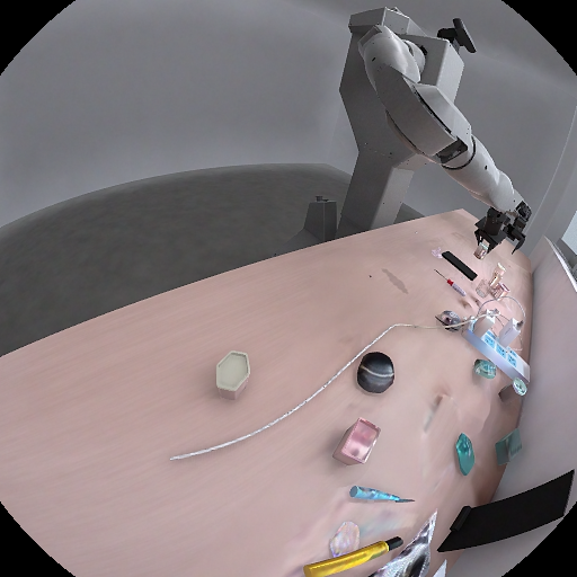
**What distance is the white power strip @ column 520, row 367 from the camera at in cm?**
37.9

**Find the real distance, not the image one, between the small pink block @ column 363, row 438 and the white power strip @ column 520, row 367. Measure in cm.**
47.6

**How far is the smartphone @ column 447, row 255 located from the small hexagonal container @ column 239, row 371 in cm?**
80.3

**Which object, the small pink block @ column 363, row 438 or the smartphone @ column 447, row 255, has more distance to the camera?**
smartphone

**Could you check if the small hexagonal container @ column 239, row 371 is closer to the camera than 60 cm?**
Yes.

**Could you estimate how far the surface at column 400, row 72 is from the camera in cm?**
25.1

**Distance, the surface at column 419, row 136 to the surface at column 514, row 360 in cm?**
53.6

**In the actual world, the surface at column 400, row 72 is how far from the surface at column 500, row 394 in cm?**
62.0

